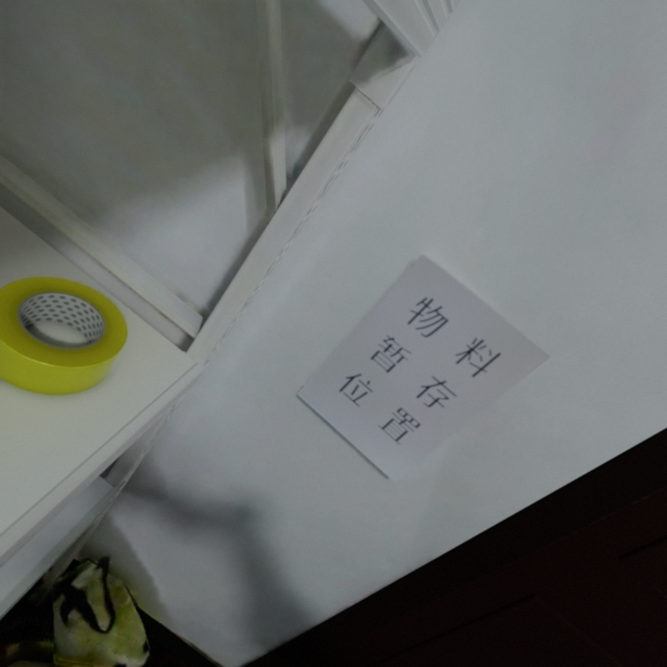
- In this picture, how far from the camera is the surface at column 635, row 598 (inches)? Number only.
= 29.2
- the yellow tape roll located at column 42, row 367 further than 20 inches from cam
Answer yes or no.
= no
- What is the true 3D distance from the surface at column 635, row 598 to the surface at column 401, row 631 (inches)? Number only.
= 18.5
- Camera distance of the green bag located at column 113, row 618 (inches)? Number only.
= 40.7
